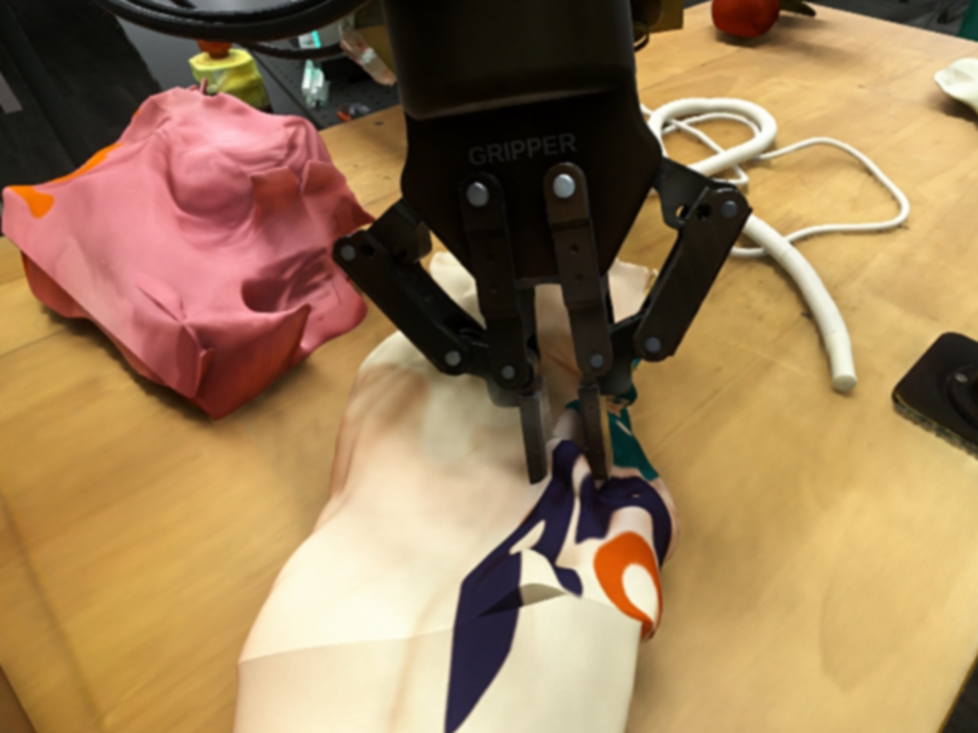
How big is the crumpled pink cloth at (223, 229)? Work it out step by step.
True size ~ 15.6 cm
Edges: (89, 319), (331, 159)
Apparent size = sqrt((331 - 89)**2 + (319 - 159)**2) = 290 px
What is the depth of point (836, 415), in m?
0.324
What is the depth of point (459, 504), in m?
0.232
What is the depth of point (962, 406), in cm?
31.4
